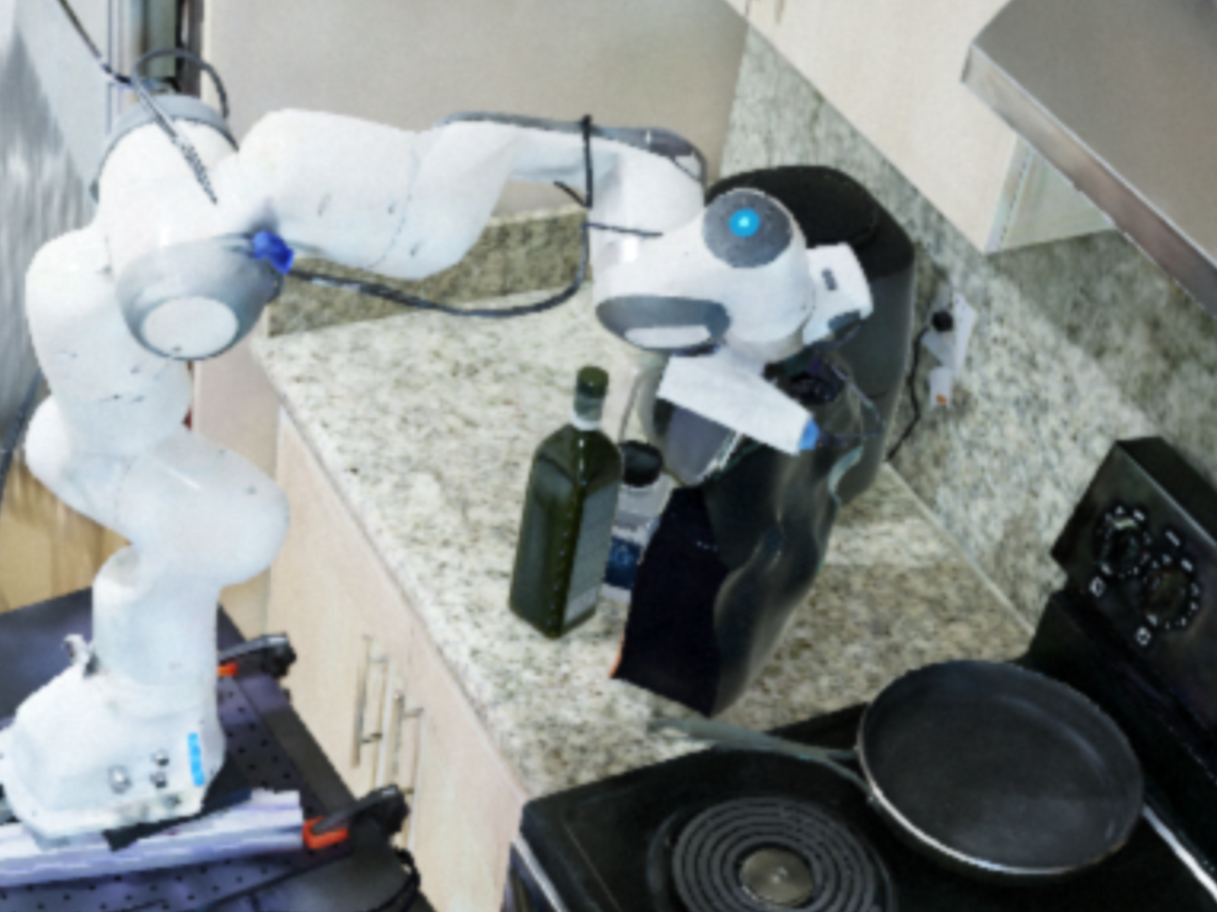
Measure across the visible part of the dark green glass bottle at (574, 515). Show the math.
Real size ≈ 9.3 cm
Edges: (522, 505), (614, 523)
Apparent size = √((614 - 522)² + (523 - 505)²) = 94 px
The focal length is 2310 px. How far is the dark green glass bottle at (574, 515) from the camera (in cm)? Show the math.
Depth = focal length · real size / apparent size = 2310 · 9.3 / 94 = 228.5 cm
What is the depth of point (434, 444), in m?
2.583
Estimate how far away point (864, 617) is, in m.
2.468
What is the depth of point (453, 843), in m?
2.567
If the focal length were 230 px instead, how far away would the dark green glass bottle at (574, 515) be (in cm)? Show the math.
Depth = focal length · real size / apparent size = 230 · 9.3 / 94 = 22.8 cm
